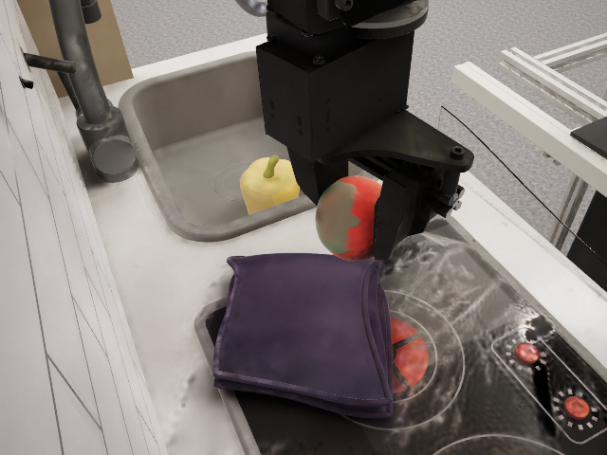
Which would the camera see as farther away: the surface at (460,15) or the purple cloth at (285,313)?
The surface at (460,15).

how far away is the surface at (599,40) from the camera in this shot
About 64.8 centimeters.

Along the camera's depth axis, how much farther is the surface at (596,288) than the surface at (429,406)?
About 5.3 centimeters.

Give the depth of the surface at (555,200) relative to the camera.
About 129.4 centimeters.

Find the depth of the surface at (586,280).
About 34.3 centimeters.

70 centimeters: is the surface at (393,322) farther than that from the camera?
No.

